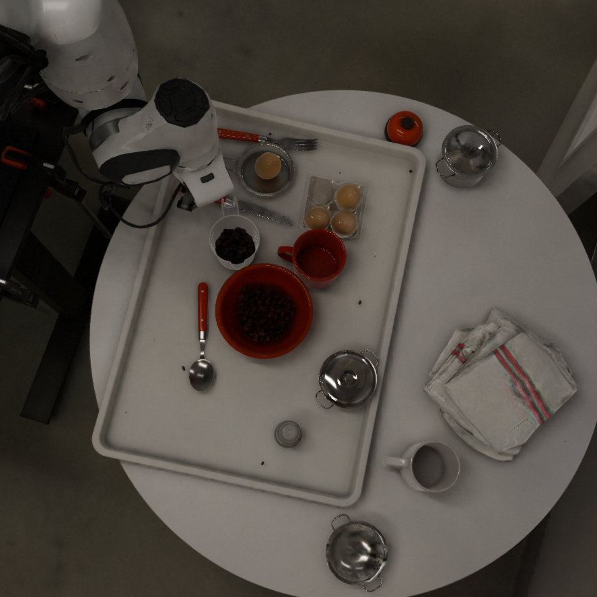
The steel colander at pixel (344, 539) sits 1.27 m from the camera.
Going straight from the clear measuring cup at pixel (216, 239) to the red handled spoon at pixel (198, 378) covers 0.24 m.
The spot at pixel (95, 325) appears at a camera distance of 1.34 m.
In the real scene, the towel at pixel (515, 376) and the spot at pixel (91, 122) are separated by 0.77 m, point to point.
